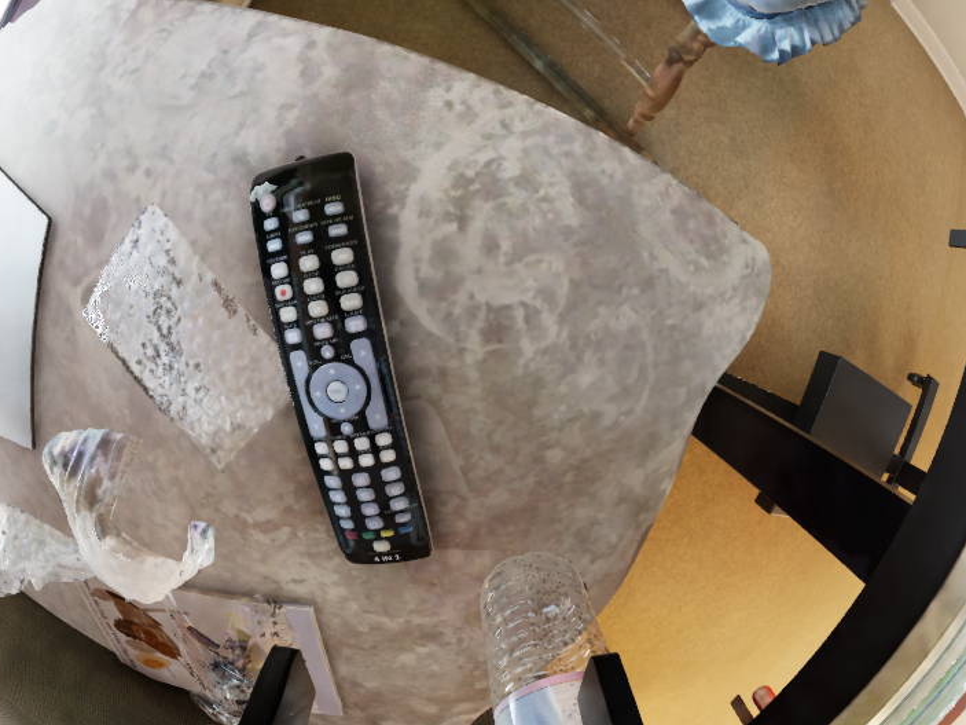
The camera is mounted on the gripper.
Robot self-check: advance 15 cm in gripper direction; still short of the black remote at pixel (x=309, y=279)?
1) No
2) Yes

1)

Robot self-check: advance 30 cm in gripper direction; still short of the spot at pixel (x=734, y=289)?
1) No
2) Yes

1)

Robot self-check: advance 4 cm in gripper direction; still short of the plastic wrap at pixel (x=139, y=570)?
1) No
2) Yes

2)

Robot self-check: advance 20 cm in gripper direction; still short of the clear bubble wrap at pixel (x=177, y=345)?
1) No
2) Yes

1)

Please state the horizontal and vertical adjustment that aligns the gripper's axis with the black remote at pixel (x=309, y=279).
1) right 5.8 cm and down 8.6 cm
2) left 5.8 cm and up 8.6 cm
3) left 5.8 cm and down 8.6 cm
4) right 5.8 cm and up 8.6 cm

2)

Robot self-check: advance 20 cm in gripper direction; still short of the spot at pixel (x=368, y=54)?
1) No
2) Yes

1)

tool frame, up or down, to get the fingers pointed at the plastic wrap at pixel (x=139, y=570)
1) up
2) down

2)

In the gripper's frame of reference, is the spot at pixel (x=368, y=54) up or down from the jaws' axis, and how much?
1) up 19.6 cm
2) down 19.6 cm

1)

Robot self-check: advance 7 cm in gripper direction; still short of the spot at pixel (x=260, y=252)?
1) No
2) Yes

2)

